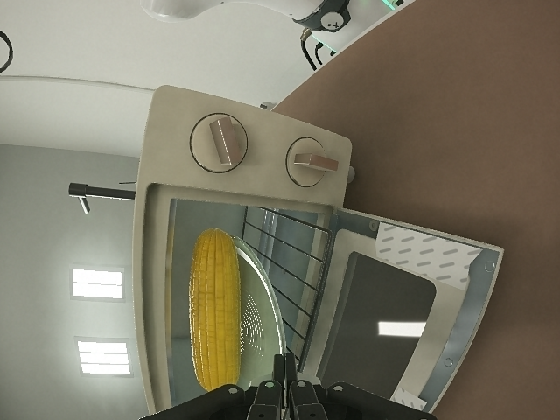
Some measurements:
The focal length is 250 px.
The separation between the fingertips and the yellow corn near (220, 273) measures 9.0 cm.
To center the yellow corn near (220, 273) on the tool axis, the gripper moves 5.2 cm to the left and 5.7 cm up.
